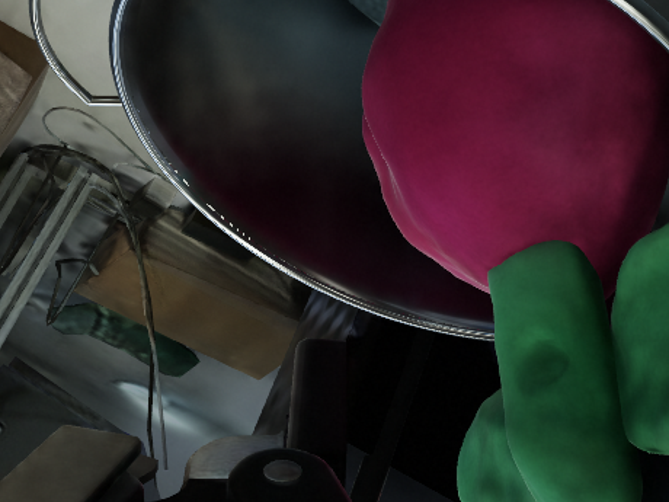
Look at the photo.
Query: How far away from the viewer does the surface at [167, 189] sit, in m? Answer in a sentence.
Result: From the lens, the surface at [167, 189] is about 1.795 m away.
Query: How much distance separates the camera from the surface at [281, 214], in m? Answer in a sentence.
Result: The range from the camera to the surface at [281, 214] is 0.205 m.
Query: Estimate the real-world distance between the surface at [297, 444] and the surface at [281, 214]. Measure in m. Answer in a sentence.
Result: The surface at [281, 214] lies at a distance from the surface at [297, 444] of about 0.078 m.
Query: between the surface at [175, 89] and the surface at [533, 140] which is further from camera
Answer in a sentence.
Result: Given the surface at [175, 89] and the surface at [533, 140], the farther one from the lens is the surface at [175, 89].
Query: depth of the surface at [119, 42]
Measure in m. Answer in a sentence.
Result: From where the picture was taken, the surface at [119, 42] is about 0.166 m away.
